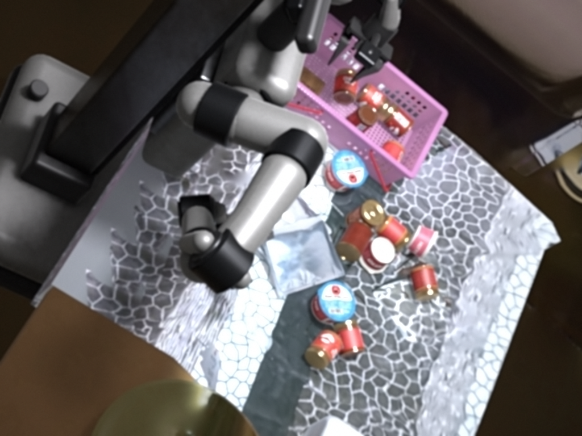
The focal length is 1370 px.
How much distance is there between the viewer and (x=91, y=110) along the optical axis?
2.51m

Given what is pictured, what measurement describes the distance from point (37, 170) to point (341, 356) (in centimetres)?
69.3

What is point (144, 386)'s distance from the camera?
7.699ft

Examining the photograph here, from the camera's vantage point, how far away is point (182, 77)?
2.38 m

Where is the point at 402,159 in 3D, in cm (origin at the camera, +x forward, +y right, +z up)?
(288.5, 23.4, 12.4)

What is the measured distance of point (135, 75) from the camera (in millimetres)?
2384

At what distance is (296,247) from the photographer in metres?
2.65

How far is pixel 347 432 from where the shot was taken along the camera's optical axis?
2477 mm

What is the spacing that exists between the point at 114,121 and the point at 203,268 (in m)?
0.55

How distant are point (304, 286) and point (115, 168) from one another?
0.49 metres

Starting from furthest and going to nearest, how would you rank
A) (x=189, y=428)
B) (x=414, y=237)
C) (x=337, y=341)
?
(x=414, y=237) → (x=337, y=341) → (x=189, y=428)

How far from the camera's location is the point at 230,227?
210.4 cm

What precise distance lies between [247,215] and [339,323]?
58.2 cm

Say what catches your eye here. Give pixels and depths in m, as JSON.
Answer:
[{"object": "blue lidded red cup", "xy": [344, 161], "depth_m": 2.775}, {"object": "red jar", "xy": [426, 279], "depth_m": 2.765}, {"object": "silver foil pouch", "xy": [299, 247], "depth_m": 2.658}, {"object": "white lidded red cup", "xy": [381, 250], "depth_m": 2.748}]

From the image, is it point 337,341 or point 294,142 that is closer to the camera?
point 294,142

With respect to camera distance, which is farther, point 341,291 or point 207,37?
point 341,291

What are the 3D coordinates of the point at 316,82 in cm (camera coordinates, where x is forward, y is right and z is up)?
(283.7, 5.2, 28.2)

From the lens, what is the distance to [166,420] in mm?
2404
